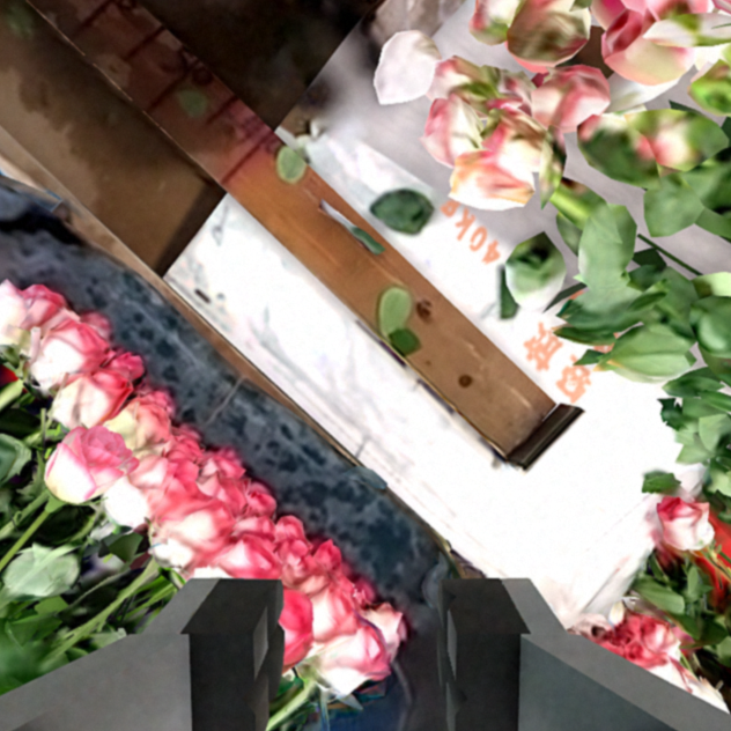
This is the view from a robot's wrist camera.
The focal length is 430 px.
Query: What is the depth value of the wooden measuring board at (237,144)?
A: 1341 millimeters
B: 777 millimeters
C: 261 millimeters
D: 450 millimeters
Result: D
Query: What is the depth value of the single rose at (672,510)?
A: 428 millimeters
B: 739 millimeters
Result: A
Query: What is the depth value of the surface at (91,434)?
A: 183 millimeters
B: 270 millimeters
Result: B
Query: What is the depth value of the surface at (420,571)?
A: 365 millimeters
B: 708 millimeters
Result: A
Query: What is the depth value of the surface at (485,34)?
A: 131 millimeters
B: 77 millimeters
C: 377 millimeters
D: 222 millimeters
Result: C
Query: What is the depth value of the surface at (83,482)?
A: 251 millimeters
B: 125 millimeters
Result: A
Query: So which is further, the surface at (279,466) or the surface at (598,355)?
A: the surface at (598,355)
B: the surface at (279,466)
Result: A
